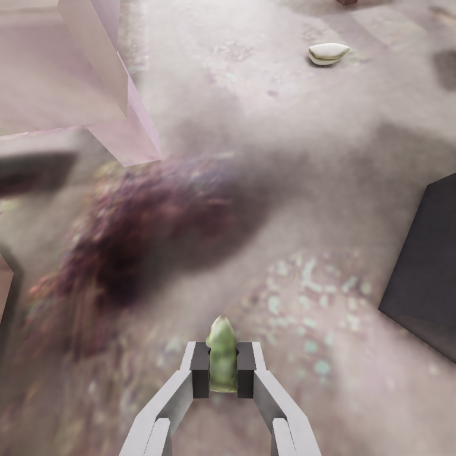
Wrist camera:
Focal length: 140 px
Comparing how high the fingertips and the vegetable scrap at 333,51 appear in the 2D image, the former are lower.
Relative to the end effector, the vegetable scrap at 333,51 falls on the right.
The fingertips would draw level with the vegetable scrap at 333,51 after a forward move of 150 mm.
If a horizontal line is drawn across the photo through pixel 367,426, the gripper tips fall above it.
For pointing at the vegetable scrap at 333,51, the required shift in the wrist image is up.
